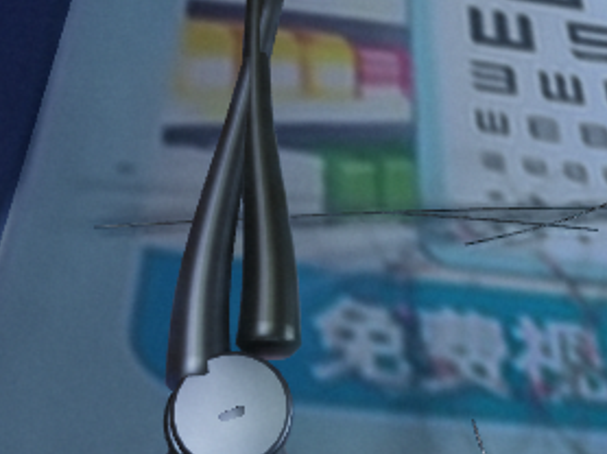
Tell me if point <22, 20> is beyond 0.1 metres from the camera. Answer in JSON. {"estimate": true}
What depth would a depth sensor at the camera report for point <105, 36>? Use meters. Answer in JSON. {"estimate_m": 0.255}
the depth at point <319, 140>? Use meters. Answer in JSON. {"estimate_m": 0.244}
